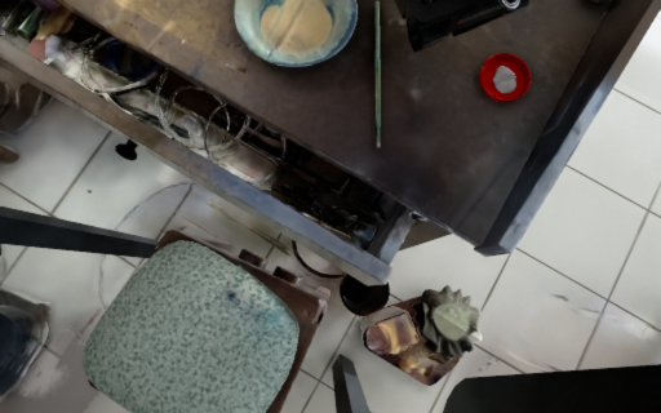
Identify the one closer to the camera: the cushioned stool seen at (296, 301) or the wooden bench drawer seen at (360, 263). Answer: the wooden bench drawer
Compute the depth of the grey-green ridged ornament seen at (455, 318) in camera coordinates. Use cm. Answer: approx. 98.2 centimeters
Estimate the distance between the camera and the spot at pixel (387, 70). Use cm. Answer: approx. 42.7 centimeters
Work out how far the speckled green cushion seen at (156, 360) is from the camera's viewpoint. Use cm. Answer: approx. 66.7 centimeters
